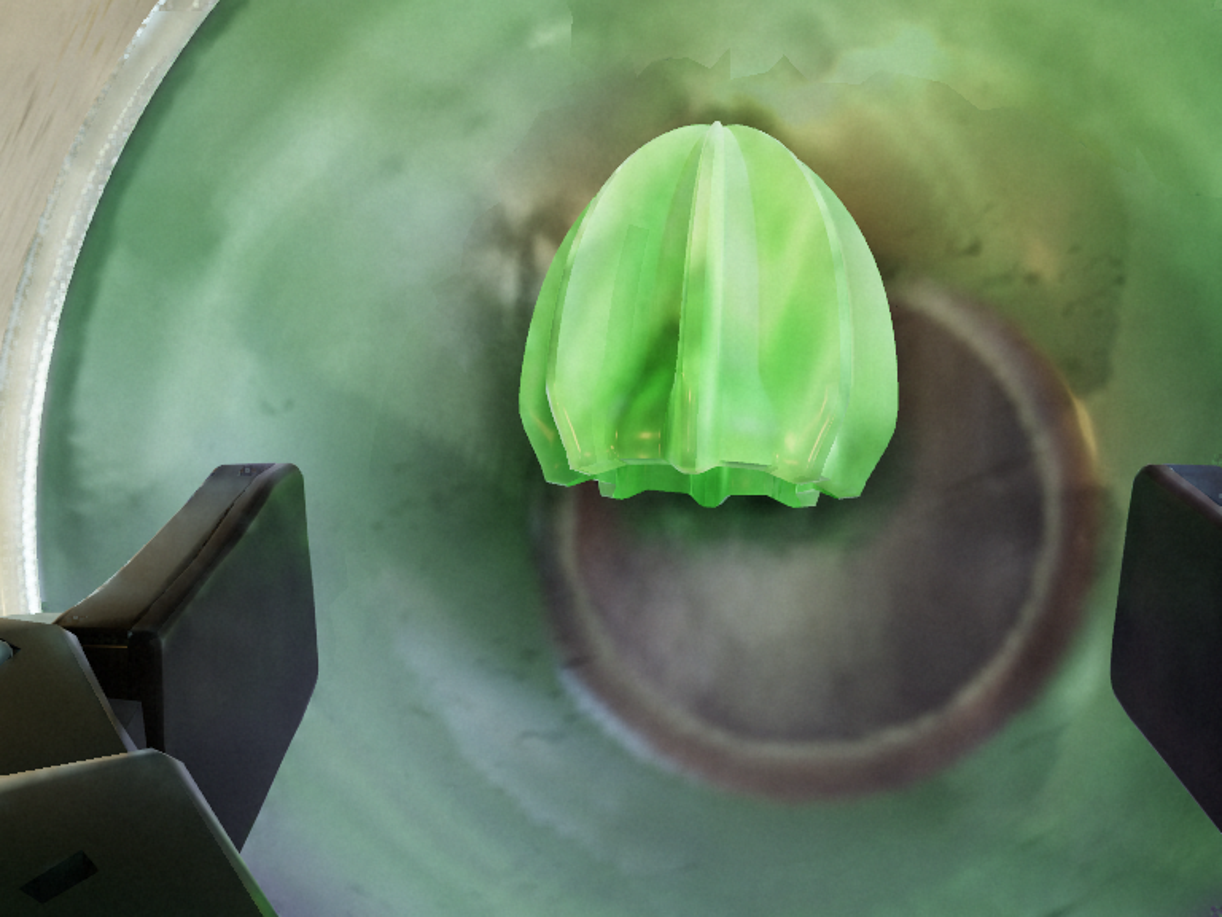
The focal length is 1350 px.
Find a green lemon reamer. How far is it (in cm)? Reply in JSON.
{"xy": [724, 346], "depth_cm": 19.1}
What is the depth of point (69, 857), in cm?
4.6
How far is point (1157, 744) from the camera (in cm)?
10.7
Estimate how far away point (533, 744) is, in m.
0.220
